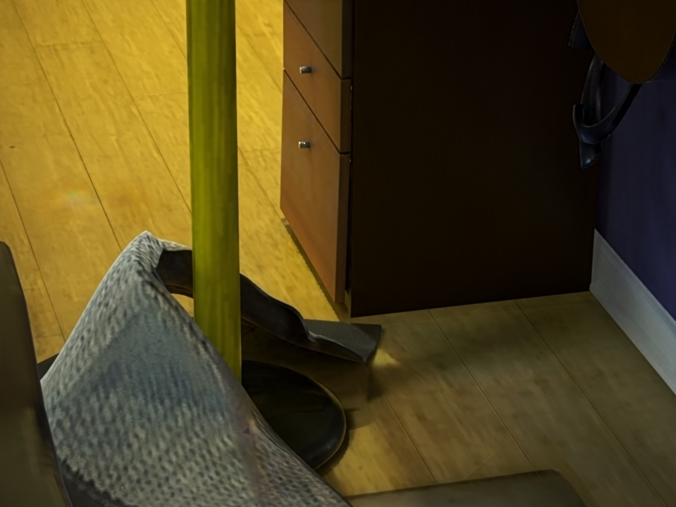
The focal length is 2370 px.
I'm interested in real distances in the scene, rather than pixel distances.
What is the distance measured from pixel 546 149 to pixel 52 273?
796 mm

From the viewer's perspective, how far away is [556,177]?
3549mm

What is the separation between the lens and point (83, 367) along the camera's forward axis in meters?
3.020

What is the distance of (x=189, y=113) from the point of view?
119.67 inches

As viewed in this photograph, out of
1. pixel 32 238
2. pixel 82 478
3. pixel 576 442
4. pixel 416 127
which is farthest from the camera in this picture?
pixel 32 238

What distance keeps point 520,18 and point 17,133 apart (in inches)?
45.12

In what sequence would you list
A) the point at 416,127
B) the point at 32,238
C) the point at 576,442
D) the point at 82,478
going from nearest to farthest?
the point at 82,478, the point at 576,442, the point at 416,127, the point at 32,238

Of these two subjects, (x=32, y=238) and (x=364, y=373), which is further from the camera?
(x=32, y=238)

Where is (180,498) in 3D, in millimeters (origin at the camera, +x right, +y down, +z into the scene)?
(-195, 303, 2922)

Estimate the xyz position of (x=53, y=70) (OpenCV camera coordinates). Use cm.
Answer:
(-53.9, -34.6, 447.6)

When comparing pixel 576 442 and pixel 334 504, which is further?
pixel 576 442

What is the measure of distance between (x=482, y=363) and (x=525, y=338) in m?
0.105

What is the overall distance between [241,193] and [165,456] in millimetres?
1064

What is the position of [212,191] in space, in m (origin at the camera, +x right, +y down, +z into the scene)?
(-0.163, -0.080, 3.063)

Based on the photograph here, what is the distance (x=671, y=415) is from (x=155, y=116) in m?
1.341

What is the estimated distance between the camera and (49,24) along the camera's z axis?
4.704 metres

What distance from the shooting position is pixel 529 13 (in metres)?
3.420

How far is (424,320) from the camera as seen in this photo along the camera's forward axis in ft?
11.658

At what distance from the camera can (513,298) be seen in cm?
362.0

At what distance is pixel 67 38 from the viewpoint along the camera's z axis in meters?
4.634

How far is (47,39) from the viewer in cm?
462.8

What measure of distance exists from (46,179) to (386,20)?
0.887 m

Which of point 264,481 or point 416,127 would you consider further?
point 416,127
